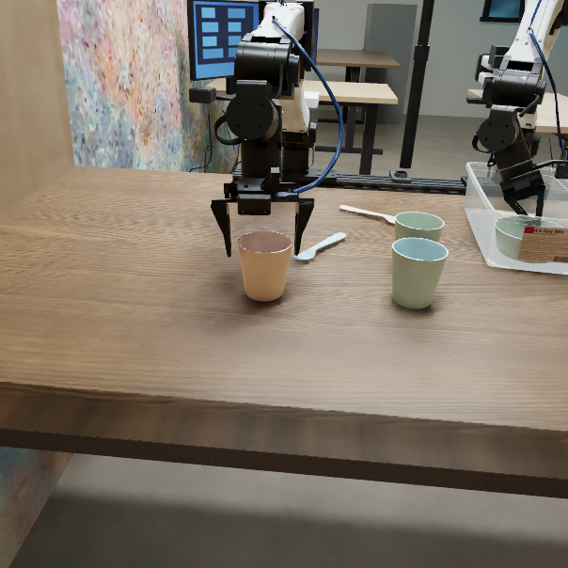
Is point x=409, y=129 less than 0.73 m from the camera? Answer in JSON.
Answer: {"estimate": false}
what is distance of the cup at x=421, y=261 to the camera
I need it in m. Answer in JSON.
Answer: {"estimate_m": 0.680}
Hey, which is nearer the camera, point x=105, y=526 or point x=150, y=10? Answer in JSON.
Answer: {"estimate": "point x=105, y=526"}
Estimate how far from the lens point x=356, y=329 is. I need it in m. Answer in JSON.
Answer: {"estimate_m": 0.682}
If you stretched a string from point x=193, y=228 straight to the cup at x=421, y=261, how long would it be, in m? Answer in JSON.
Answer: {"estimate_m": 0.456}
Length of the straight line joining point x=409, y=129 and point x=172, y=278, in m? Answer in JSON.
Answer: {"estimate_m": 0.675}
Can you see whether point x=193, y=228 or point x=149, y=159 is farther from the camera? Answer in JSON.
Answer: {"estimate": "point x=149, y=159"}
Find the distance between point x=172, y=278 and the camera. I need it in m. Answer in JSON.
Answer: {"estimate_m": 0.786}
